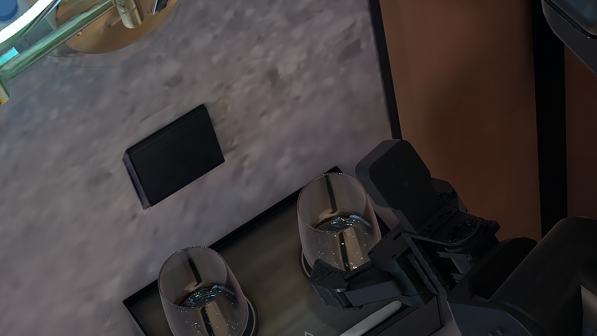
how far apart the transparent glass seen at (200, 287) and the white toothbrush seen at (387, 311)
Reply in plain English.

Straight line: 0.19 meters.

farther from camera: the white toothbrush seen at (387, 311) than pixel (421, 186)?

Yes

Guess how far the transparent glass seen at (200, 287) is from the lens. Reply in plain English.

Roughly 1.62 meters from the viewpoint.

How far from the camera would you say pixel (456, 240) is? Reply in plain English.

It's 1.33 meters away.

